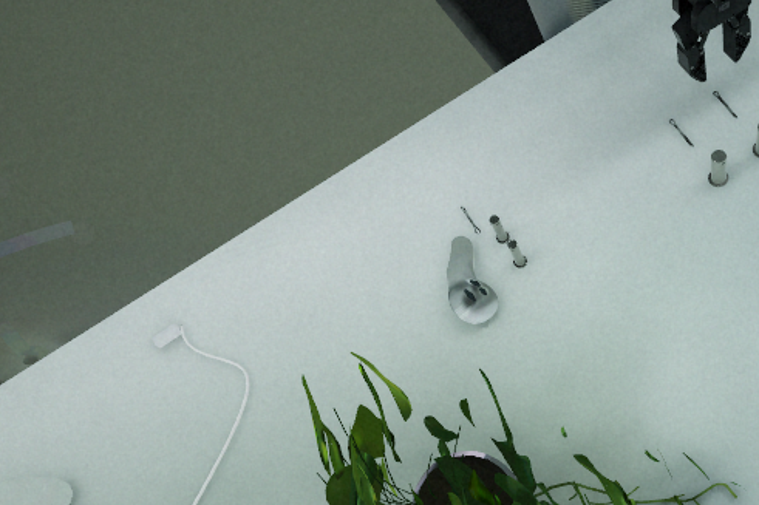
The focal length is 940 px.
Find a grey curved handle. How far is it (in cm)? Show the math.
Position in the image: (475, 300)
Edge pixels: (451, 253), (483, 322)
Size in pixels = √((483 - 451)² + (322 - 253)²) = 76 px
Physical size ≈ 10.5 cm
Distance = focal length · physical size / size in pixels = 940 · 10.5 / 76 = 129.9 cm
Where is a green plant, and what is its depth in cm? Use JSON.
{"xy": [351, 488], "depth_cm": 95.0}
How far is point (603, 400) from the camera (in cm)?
119.0
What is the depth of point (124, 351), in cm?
142.2
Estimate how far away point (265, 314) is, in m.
1.380
